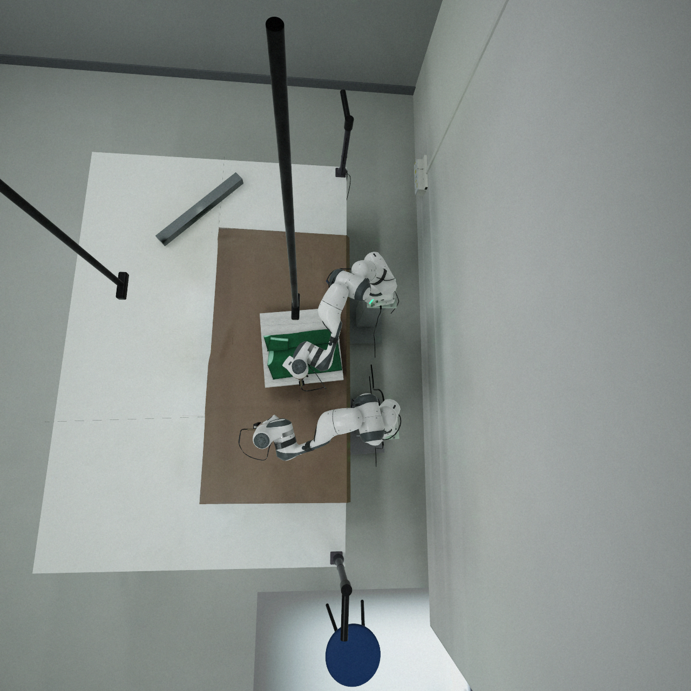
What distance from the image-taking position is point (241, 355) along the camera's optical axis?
2449 mm

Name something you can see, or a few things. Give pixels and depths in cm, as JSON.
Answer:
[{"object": "blue disc", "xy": [355, 661], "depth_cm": 244.7}, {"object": "bar", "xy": [178, 224], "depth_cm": 252.2}, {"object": "board", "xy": [282, 322], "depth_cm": 241.7}]

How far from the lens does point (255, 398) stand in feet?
7.899

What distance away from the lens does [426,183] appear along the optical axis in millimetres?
3257

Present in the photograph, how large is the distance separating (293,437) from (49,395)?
7.070ft

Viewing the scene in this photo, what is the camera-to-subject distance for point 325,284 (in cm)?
258.3

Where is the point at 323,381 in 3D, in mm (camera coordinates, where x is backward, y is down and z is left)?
(-2370, 198, 124)

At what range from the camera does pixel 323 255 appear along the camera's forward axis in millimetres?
2620

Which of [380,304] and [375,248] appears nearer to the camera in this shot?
[380,304]

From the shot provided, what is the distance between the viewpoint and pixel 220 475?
7.572 ft

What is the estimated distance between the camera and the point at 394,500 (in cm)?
308.9

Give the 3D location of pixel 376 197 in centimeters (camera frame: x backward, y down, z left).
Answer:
(-357.1, -123.1, -25.3)

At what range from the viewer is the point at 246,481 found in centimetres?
231.3

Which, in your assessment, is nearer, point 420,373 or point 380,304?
point 380,304

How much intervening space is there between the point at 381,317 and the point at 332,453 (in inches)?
52.02

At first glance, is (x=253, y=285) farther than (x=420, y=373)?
No

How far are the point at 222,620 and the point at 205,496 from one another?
45.36 inches

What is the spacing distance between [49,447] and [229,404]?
1.543m
